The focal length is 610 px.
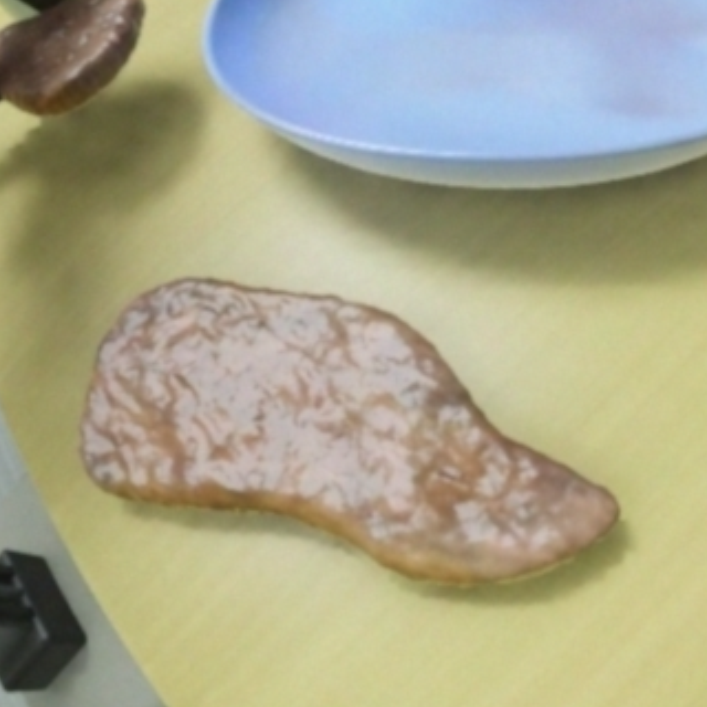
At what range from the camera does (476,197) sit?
0.17m

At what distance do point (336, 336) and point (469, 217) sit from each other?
2.13 inches

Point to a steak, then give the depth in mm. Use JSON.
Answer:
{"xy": [49, 80], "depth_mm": 185}

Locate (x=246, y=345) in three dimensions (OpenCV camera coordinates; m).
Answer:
(-0.027, -0.002, 0.152)

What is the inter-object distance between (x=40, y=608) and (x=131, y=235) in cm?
67.6

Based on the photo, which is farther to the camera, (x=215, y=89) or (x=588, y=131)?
(x=215, y=89)

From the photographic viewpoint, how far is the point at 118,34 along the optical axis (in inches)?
7.19

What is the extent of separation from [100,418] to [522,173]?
0.12m

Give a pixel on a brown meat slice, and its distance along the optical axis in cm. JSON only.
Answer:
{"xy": [352, 414], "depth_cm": 13.6}

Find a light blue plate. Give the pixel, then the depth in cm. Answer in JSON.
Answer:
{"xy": [363, 60], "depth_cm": 20.3}

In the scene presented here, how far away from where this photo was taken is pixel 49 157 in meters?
0.25

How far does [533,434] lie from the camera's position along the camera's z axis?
5.38 inches

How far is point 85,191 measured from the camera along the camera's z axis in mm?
226

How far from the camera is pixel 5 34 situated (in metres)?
0.22

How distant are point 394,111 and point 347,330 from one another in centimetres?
8.4

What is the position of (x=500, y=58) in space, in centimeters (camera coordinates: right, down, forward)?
(4.5, -10.2, 18.7)

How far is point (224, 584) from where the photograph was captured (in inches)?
5.61

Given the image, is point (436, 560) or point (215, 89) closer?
point (436, 560)

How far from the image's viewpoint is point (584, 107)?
0.17 metres

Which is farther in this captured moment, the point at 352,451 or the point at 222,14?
the point at 222,14
